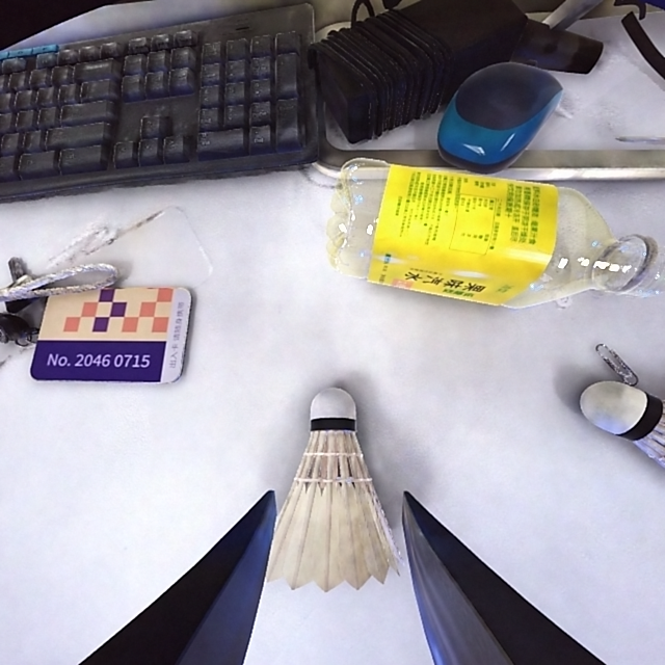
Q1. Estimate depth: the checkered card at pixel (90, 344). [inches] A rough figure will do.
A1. Estimated at 7 in.

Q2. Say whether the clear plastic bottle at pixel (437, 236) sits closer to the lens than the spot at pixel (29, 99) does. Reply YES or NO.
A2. YES

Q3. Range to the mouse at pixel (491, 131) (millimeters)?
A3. About 159 mm from the camera.

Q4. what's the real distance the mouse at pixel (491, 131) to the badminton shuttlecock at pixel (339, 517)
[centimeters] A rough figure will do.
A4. approx 22 cm

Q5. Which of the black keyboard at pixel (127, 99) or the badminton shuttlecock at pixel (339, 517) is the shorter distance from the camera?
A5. The badminton shuttlecock.

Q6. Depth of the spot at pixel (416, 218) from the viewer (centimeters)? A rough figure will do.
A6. Approximately 13 cm.

